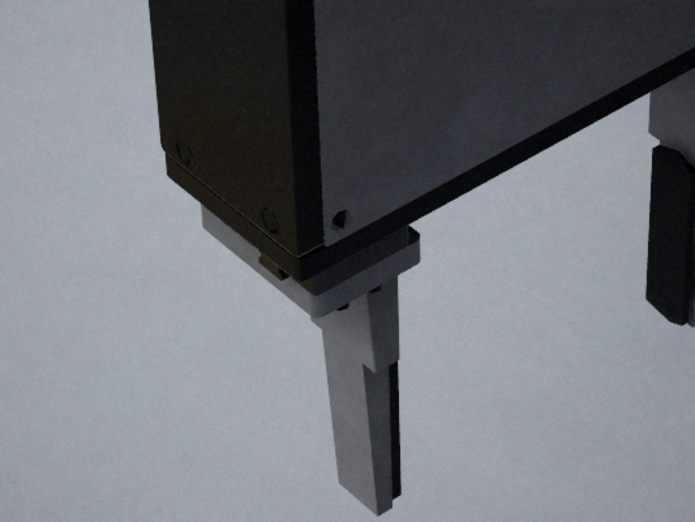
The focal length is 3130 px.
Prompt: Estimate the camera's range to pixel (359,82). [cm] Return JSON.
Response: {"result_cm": 56.5}

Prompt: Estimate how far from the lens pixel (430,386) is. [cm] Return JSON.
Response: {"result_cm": 93.1}

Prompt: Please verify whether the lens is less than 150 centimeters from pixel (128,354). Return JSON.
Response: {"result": true}

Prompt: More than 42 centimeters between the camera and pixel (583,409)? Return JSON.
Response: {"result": true}

